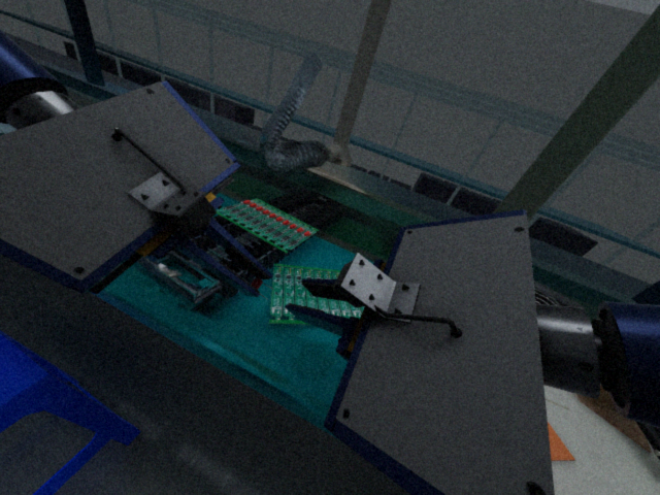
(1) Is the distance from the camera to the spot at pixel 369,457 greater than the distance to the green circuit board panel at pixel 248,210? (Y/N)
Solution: N
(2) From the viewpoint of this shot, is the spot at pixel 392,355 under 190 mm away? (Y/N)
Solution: Y
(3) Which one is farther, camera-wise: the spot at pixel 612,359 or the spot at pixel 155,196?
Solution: spot at pixel 155,196
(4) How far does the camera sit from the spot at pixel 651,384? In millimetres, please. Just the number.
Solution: 67
